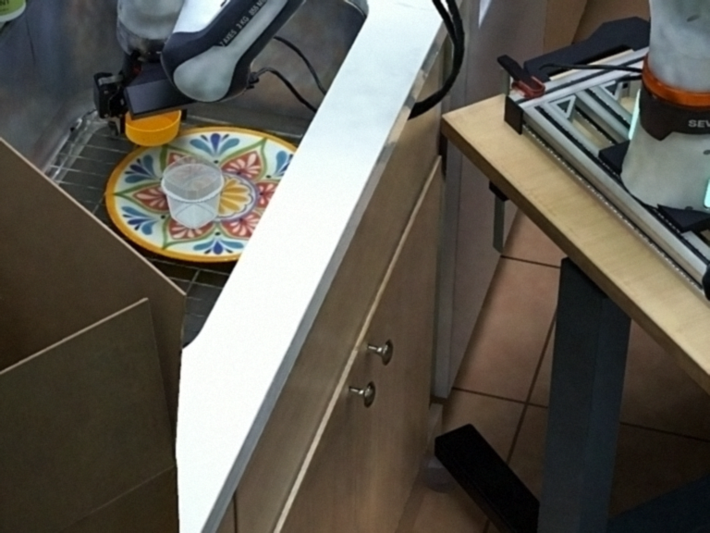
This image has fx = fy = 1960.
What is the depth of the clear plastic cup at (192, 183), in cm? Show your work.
True span ~ 8.4 cm
Opposite edges: (183, 157), (207, 223)
Span in the image = sqrt((207 - 183)**2 + (223 - 157)**2) = 70 px
Depth = focal length * true span / span in the image = 1960 * 8.4 / 70 = 235.2 cm
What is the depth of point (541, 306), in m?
3.31
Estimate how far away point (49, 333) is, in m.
1.62
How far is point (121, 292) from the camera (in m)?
1.51
